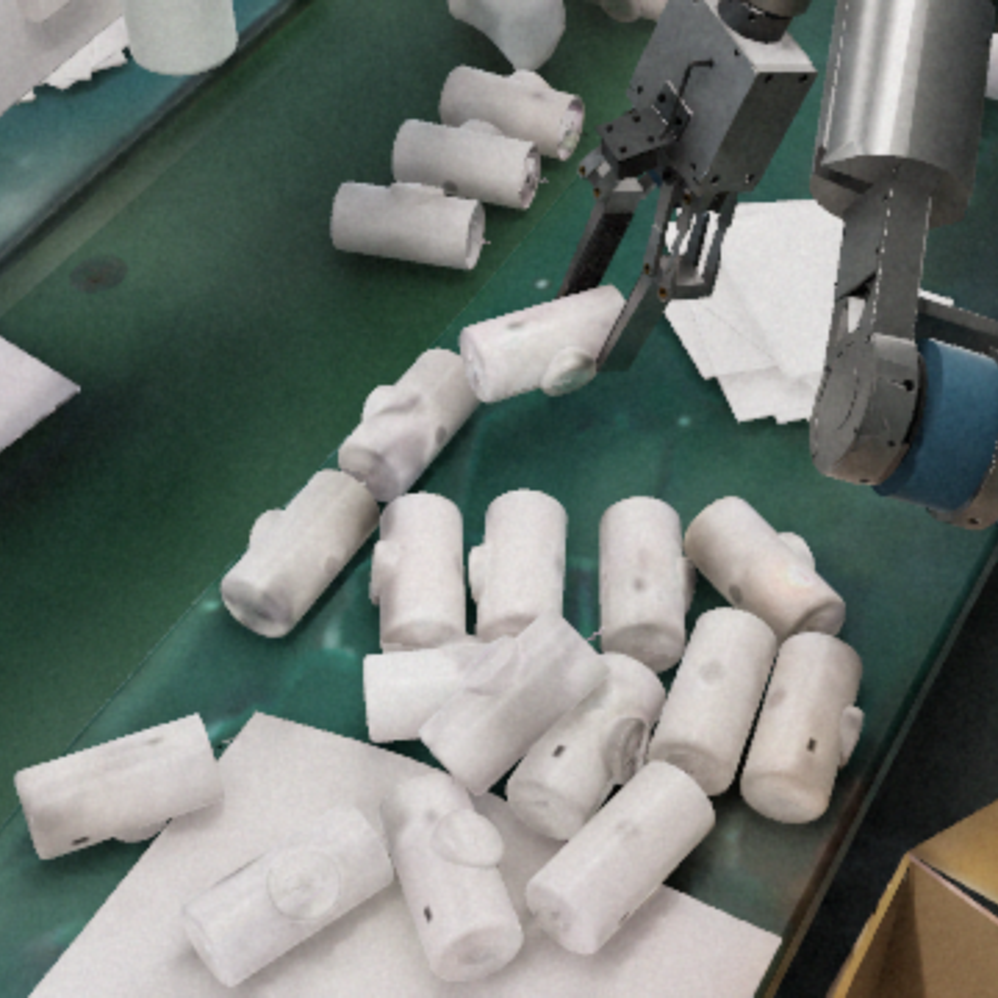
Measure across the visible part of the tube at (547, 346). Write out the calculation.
Physical size ≈ 5.2 cm
Edge pixels: (535, 305), (561, 393)
Apparent size = sqrt((561 - 535)^2 + (393 - 305)^2) = 92 px
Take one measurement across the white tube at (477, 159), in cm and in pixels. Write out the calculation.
Physical size ≈ 10.1 cm
Edge pixels: (394, 143), (540, 172)
Apparent size = sqrt((540 - 394)^2 + (172 - 143)^2) = 149 px
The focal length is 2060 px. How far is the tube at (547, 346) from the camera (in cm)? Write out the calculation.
Distance from the camera = focal length * physical size / apparent size = 2060 * 5.2 / 92 = 116.4 cm
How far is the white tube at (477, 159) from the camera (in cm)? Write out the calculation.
Distance from the camera = focal length * physical size / apparent size = 2060 * 10.1 / 149 = 139.6 cm
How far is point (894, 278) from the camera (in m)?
0.862
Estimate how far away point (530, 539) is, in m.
1.115
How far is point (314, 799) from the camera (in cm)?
104.3
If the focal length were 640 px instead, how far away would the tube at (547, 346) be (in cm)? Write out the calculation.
Distance from the camera = focal length * physical size / apparent size = 640 * 5.2 / 92 = 36.2 cm
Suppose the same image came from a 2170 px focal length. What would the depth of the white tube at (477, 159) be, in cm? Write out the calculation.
Distance from the camera = focal length * physical size / apparent size = 2170 * 10.1 / 149 = 147.1 cm
